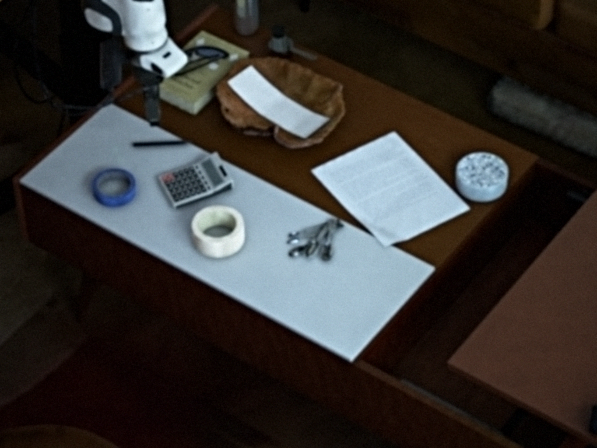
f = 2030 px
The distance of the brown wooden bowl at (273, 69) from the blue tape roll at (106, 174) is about 0.48 meters.
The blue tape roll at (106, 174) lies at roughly 4.31 meters from the camera.
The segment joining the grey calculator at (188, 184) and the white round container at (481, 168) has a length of 0.62 meters.
